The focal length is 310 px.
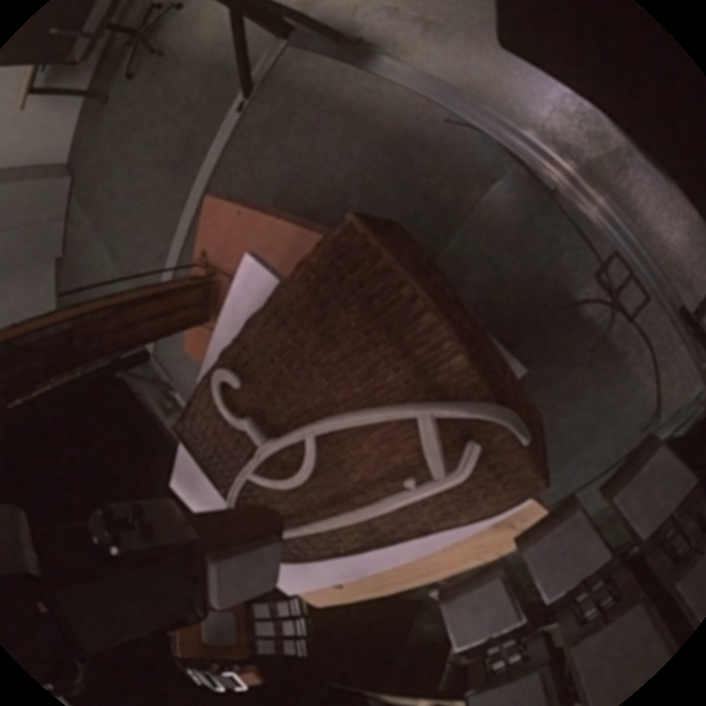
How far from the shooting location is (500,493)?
0.689 ft

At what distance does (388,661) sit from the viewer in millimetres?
1081

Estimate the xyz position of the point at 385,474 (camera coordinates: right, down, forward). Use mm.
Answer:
(29, 104, 254)

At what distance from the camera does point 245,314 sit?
1.371 ft

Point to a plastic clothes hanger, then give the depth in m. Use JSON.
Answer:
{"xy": [521, 430], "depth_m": 0.166}

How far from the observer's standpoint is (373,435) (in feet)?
0.805

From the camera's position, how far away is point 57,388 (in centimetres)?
115.2

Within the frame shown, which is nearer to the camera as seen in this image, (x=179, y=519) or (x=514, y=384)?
(x=179, y=519)

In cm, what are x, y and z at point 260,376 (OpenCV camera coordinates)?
(-8.5, 2.2, 27.8)

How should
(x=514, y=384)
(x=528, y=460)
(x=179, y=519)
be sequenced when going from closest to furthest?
(x=179, y=519) < (x=528, y=460) < (x=514, y=384)

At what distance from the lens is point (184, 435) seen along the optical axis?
0.375 m

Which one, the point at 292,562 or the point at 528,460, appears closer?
the point at 528,460

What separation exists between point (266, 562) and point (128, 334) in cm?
79.9

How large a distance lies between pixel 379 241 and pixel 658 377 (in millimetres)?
1100

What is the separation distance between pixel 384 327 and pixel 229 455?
0.253 meters

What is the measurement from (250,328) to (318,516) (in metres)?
0.214

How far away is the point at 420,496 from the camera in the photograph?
211 mm

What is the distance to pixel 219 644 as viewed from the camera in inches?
12.56
